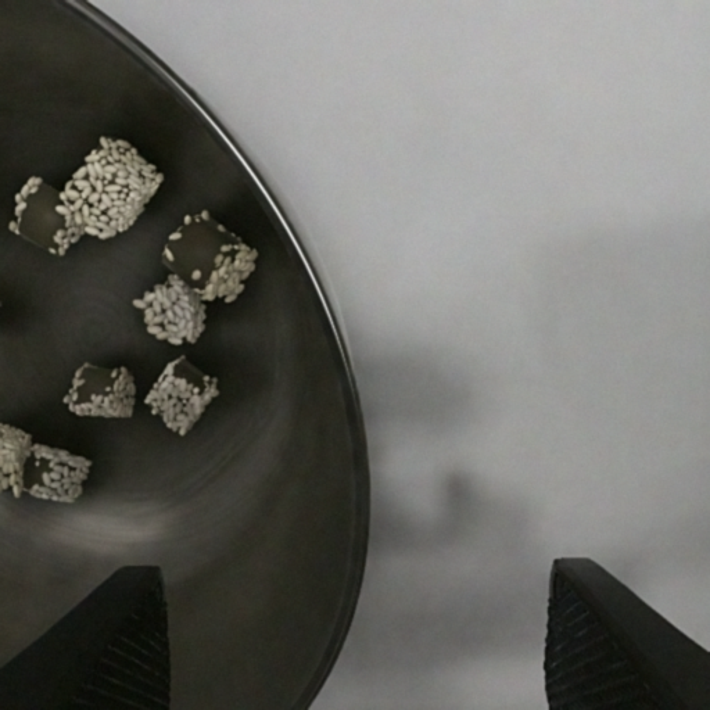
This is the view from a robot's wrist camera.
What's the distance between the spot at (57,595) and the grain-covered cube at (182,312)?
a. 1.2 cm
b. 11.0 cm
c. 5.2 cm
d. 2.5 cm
b
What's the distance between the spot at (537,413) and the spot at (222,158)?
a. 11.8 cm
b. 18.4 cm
a
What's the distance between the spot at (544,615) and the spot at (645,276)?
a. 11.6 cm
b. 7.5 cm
a
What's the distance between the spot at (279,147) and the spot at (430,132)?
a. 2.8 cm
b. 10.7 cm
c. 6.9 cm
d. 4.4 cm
d
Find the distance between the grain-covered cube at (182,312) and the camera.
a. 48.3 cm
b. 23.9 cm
b
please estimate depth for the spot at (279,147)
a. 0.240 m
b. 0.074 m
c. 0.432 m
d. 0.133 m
a
